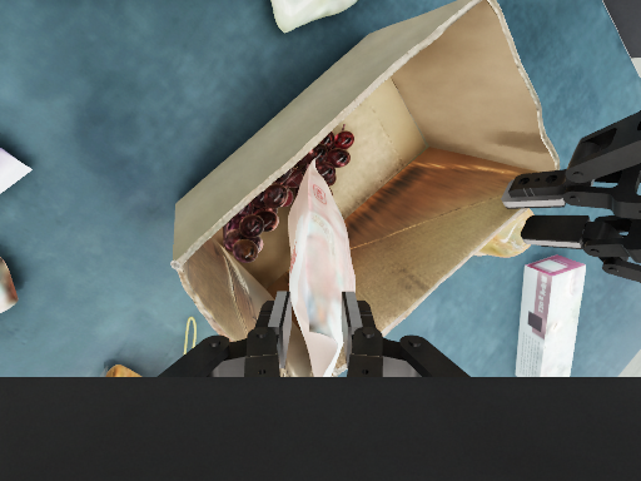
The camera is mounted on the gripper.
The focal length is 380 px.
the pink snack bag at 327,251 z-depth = 23.4 cm
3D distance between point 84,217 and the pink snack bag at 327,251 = 21.7 cm
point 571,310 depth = 50.4 cm
